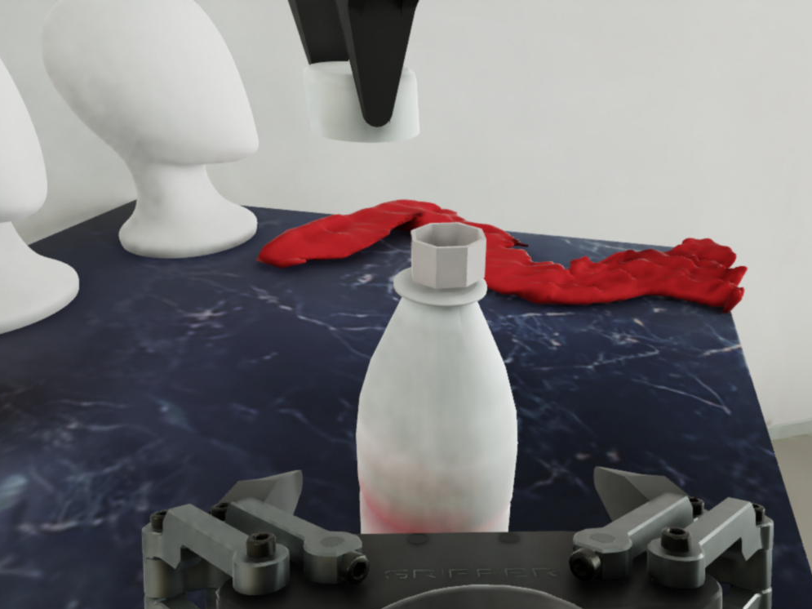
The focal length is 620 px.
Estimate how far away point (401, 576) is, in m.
0.119
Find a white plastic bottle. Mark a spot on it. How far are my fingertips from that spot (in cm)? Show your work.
Where the fingertips would meet: at (447, 467), depth ≈ 23.2 cm
White plastic bottle: at (444, 362), depth ≈ 21.4 cm
Forward = object depth − fingertip depth = 21.4 − 23.2 = -1.8 cm
Right of the fingertips ≈ -0.1 cm
Down from the fingertips ≈ -4.0 cm
Straight-line distance = √(forward² + right² + down²) = √((-1.8)² + (-0.1)² + (-4.0)²) = 4.4 cm
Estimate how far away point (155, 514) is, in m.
0.146
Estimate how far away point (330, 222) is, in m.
0.747
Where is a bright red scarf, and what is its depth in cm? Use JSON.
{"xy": [686, 272], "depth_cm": 63.3}
